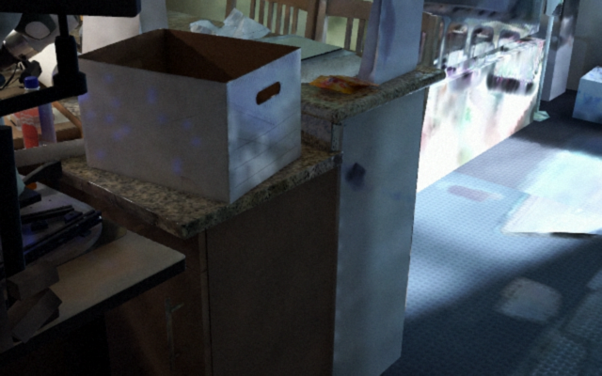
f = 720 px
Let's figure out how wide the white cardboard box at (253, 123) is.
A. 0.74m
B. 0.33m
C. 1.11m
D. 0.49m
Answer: D.
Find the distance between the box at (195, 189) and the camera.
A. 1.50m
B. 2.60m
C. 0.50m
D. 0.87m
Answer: A.
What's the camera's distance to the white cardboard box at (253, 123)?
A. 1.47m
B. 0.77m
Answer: A.
